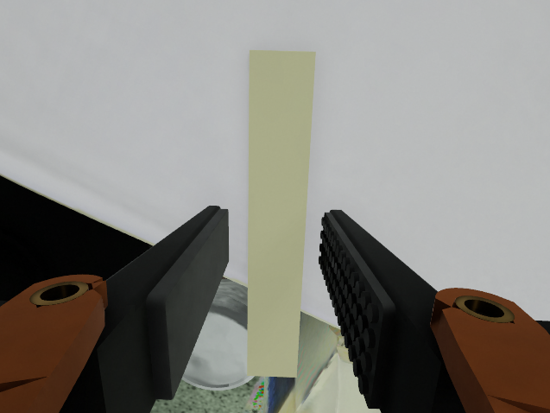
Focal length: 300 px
Please compute the straight-line distance between the cream strip near [281, 115] and the point at [204, 357]. Reply in plain English.
The distance is about 82.8 centimeters.
how far away is the cream strip near [281, 115] from the camera in this shot
Reply in plain English.
Estimated at 12.0 centimeters.
is the point at [301, 142] nearer to camera compared to the point at [336, 276]
Answer yes or no.
no
Estimate the camera's range to the point at [204, 357]. Reply in plain English.
Roughly 79.3 centimeters.
If you measured from the camera, would the point at [286, 52] or the point at [5, 215] be closer? Reply in plain English.
It looks like the point at [286, 52] is nearer.
